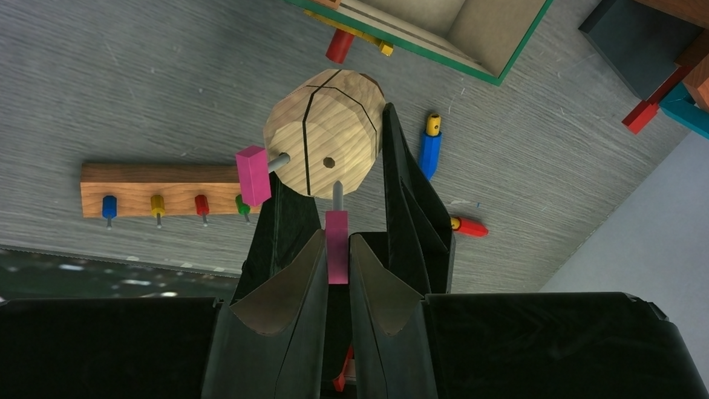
What's the distance to the red tapered cylinder @ <473, 226> from the camera position, in cm?
54.8 cm
Which sits further from the lens, point <6, 203> or the blue tapered cylinder @ <428, 164>?
the blue tapered cylinder @ <428, 164>
Point <211, 190>: how much farther than point <516, 33>, in cm?
5.0 cm
What distance is point <462, 220> from the camera at, in cm?
53.7 cm
Give me the depth of point <14, 45>. Answer in cm.
28.9 cm
Which is at less depth: point <284, 350> or point <522, 75>?
point <284, 350>
How distant is the blue tapered cylinder @ <428, 164> from the red tapered cylinder @ <473, 226>, in cm?
13.3 cm
